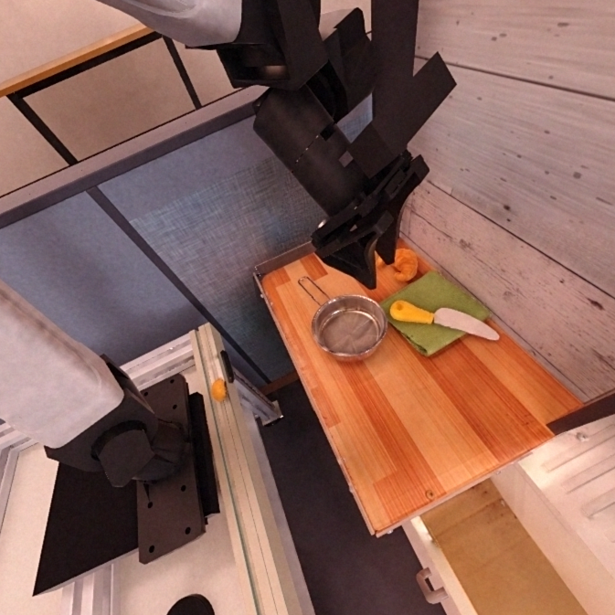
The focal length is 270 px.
I'd like to know which is nearer the camera: the orange croissant at 408,262 or the toy knife at 444,315. toy knife
Which is further off, the green napkin at 423,289 or the surface at 11,314? green napkin at 423,289
What's the camera's distance to the surface at 340,57? I need it in millimeters. Just the number. 231
what depth is the silver metal saucepan at 341,324 at
I need it in millimeters. Just the number. 390
Give me the direct distance from the surface at 354,359 to the orange croissant at 408,262. I need it in millimeters. Just the number. 173
Given the surface at 354,359 and the surface at 296,444, return the one farther from the camera. surface at 296,444
